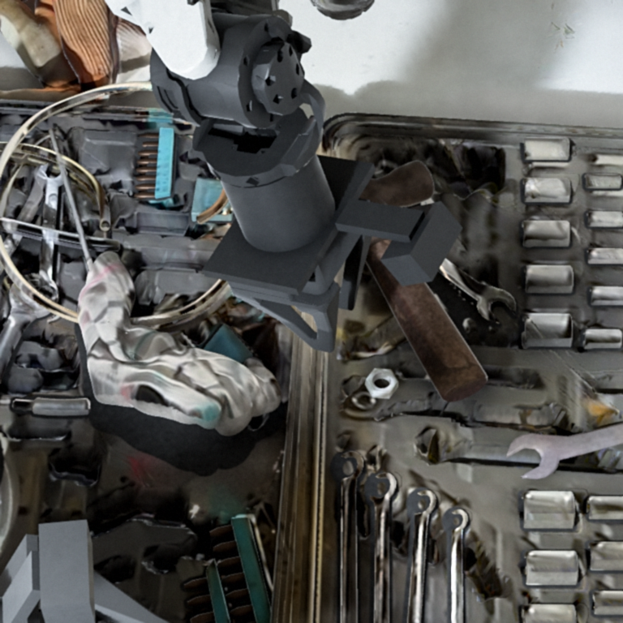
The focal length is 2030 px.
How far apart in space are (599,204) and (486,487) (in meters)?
0.24

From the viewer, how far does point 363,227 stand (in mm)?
1150

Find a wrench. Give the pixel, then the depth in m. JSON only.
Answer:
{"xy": [48, 185], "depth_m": 1.381}

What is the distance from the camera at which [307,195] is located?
115.5cm

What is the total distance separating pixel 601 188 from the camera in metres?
1.39

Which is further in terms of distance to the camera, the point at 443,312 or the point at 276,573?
the point at 443,312

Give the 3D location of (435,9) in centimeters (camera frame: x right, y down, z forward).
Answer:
(9.3, -22.7, 152.3)

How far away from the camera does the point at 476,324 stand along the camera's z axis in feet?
4.36

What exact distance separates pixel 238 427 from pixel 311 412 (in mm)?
59

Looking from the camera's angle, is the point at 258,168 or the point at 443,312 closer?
the point at 258,168

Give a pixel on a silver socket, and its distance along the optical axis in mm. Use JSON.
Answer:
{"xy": [560, 190], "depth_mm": 1382}

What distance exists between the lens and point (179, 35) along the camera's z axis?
107.2cm

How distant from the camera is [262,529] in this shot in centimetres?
124.9

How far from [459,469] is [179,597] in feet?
0.63

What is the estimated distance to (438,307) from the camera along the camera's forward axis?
1304 mm

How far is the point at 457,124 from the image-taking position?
1.41 meters

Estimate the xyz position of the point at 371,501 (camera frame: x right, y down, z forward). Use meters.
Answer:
(0.037, 0.118, 1.263)

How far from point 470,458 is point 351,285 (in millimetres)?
138

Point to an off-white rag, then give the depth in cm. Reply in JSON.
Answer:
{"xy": [237, 392], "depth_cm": 124.8}

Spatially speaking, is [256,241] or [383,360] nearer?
[256,241]
